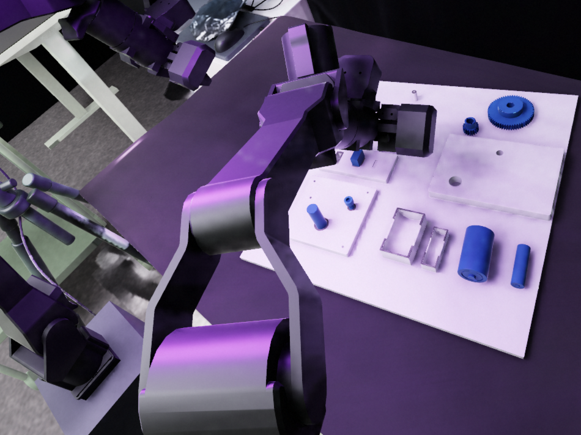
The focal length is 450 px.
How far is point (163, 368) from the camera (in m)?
0.204
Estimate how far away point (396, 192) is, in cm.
64.1
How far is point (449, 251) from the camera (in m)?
0.560
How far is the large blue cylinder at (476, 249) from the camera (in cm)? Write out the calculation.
True size ≈ 6.5 cm
Edge pixels: (471, 281), (480, 226)
Apparent size = √((480 - 471)² + (281 - 226)²) = 56 px
Distance from the camera = focal length × true size / apparent size = 450 × 6.5 / 56 = 52.2 cm
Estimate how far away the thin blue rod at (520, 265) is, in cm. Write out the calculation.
True size ≈ 5.1 cm
Edge pixels: (517, 288), (524, 244)
Apparent size = √((524 - 517)² + (288 - 244)²) = 45 px
Distance from the camera = focal length × true size / apparent size = 450 × 5.1 / 45 = 51.0 cm
